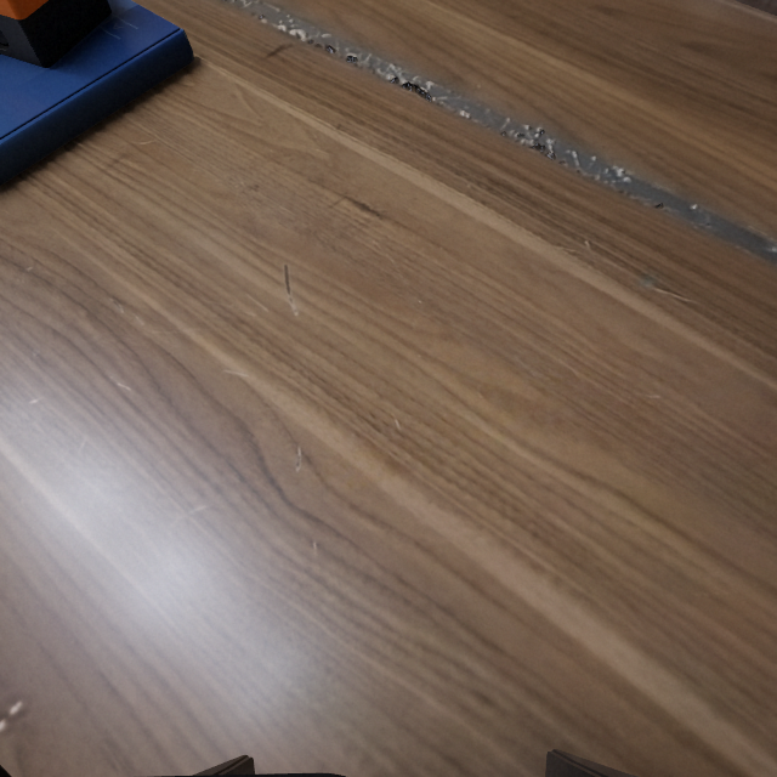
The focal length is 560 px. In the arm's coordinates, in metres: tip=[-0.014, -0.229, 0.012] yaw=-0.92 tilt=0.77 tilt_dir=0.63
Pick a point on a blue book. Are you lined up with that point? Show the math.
Blue book: pixel (80, 78)
Where the gripper would land if it went straight down: (394, 736)
Error right in the picture ~ -0.204 m
Error up in the picture ~ 0.386 m
Picture right, in the arm's axes = (cos(yaw), sin(yaw)) = (cos(-0.92), sin(-0.92)) = (0.606, -0.796)
Picture up, in the arm's axes = (-sin(yaw), cos(yaw)) = (0.796, 0.606)
Move = error right * picture right + error up * picture up = -0.204 * (0.606, -0.796) + 0.386 * (0.796, 0.606) = (0.184, 0.396) m
Goal = tip + move = (-0.014, -0.229) + (0.184, 0.396) = (0.170, 0.167) m
Distance to move = sqrt(0.184**2 + 0.396**2) = 0.437 m
Lined up (within 0.02 m)? 0.437 >= 0.02, so no
